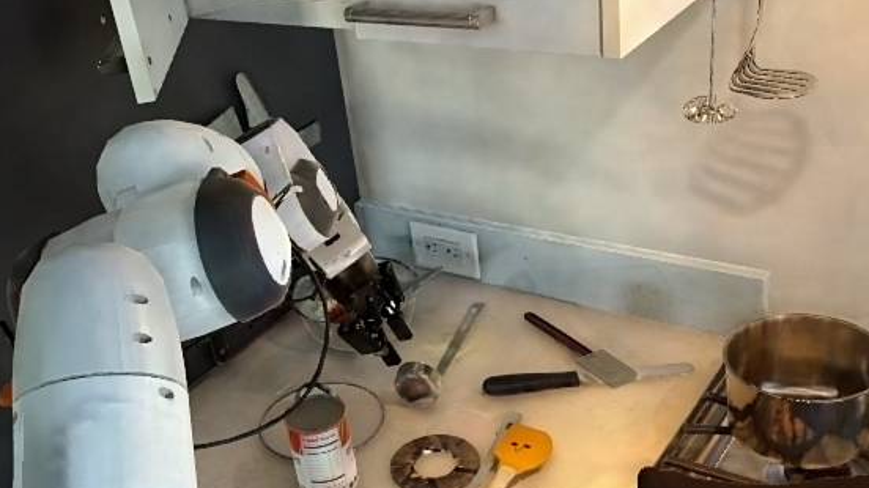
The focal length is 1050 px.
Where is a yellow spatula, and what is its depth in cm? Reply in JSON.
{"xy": [512, 457], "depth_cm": 127.3}
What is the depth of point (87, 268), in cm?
66.5
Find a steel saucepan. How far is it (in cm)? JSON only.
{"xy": [811, 417], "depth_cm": 109.9}
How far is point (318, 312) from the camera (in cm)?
163.6
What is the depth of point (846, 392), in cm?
122.3
